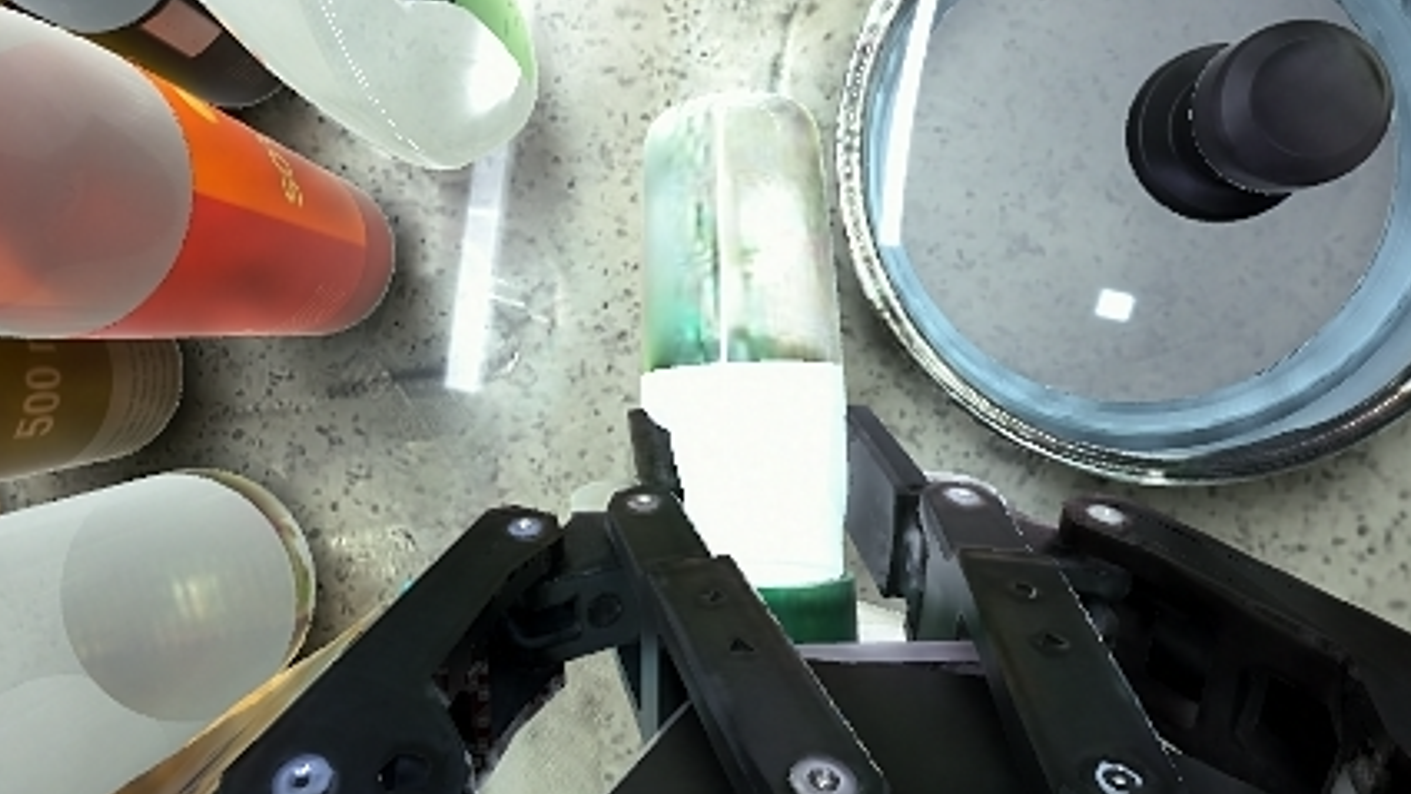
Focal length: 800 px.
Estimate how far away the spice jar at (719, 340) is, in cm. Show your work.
True span: about 3.9 cm
Opposite edges: (641, 340), (839, 340)
Span in pixels = 839 - 641 = 198 px
Depth = focal length * true span / span in pixels = 800 * 3.9 / 198 = 15.8 cm
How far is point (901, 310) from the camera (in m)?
0.241
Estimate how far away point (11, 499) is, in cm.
29.4
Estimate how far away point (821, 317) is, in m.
0.155
